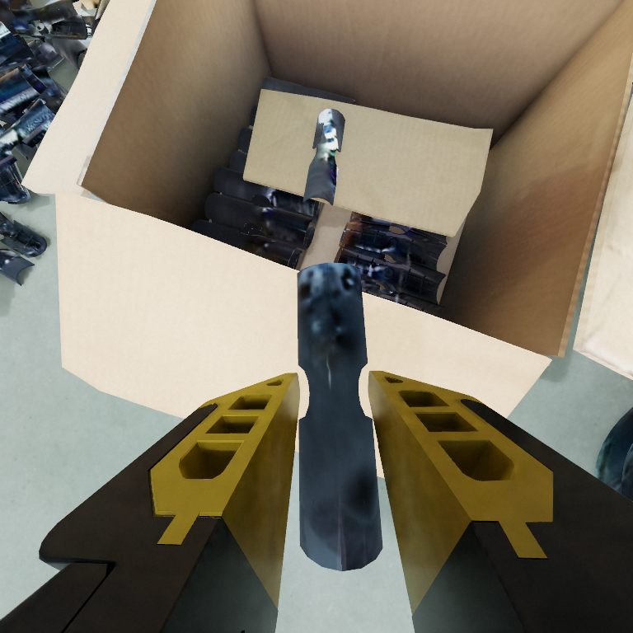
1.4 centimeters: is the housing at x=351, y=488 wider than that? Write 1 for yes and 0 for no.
1
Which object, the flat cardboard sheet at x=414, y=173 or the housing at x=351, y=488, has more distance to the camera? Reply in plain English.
Looks like the flat cardboard sheet.
